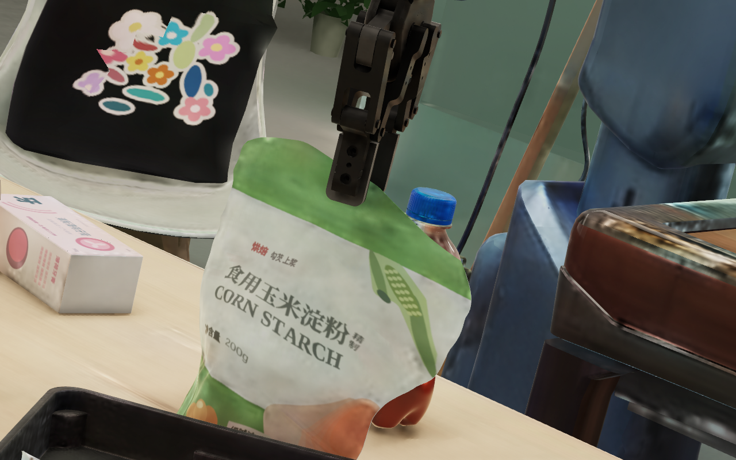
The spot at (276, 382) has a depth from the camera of one hundred eighteen centimetres.
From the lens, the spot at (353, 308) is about one hundred seventeen centimetres away.
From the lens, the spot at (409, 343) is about one hundred eighteen centimetres away.
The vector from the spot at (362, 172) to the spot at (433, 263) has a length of seven centimetres.
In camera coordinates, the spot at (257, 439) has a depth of one hundred seventeen centimetres.
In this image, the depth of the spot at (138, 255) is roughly one hundred forty-five centimetres.
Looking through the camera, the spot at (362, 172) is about one hundred fifteen centimetres away.
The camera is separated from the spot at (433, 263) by one hundred eighteen centimetres.
